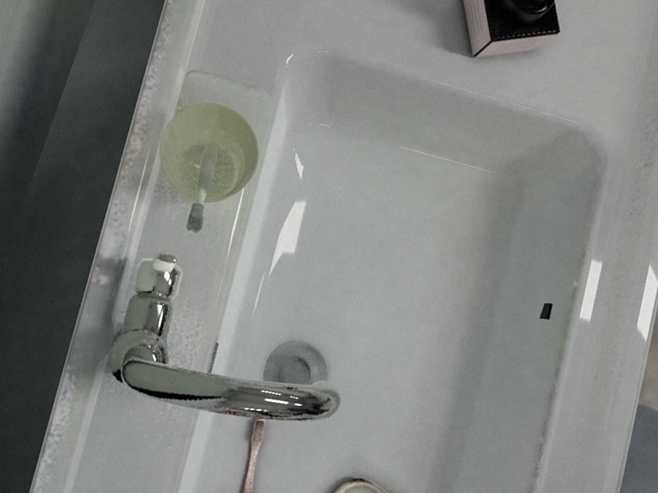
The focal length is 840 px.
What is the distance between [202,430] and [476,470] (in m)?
0.291

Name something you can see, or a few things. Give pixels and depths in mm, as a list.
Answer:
- tap lever (167,274): 654 mm
- toothbrush (202,192): 633 mm
- chrome tap (143,315): 648 mm

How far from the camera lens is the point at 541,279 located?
86.4cm

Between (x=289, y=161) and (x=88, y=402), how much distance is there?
1.111 ft

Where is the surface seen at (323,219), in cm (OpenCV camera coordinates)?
(-0.6, -2.9, 90.8)

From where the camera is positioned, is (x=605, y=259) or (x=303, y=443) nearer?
(x=605, y=259)

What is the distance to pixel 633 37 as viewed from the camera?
82.9 centimetres

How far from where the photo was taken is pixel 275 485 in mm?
884

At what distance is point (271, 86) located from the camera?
0.772m

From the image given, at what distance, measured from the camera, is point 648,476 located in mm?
1344

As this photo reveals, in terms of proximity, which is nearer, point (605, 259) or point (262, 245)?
point (605, 259)

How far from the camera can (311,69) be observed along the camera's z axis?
2.641 feet

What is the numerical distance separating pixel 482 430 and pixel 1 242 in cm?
58.7

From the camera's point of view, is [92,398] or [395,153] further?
[395,153]

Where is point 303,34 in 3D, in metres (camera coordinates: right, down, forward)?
(-0.024, -0.197, 0.779)

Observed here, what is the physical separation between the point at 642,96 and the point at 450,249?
25.0cm

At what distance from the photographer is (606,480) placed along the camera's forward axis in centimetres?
77.2

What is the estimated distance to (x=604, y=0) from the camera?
2.711 feet
